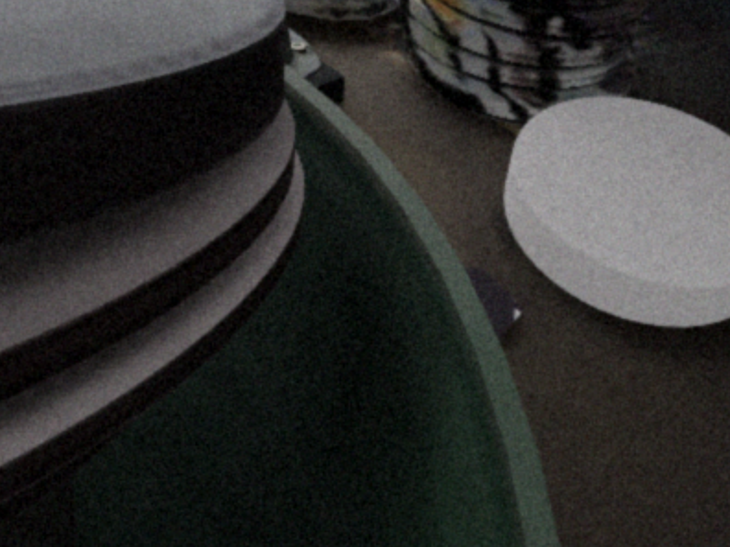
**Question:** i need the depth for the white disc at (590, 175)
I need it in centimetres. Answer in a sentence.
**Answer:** The depth is 48.6 cm.

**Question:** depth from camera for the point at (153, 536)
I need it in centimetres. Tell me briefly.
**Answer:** 35.9 cm or so.

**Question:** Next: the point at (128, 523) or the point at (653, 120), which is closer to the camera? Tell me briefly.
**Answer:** The point at (128, 523), by the look of it.

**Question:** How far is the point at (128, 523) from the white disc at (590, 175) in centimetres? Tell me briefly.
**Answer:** About 34.2 cm apart.

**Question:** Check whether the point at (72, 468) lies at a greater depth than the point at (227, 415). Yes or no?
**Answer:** No.

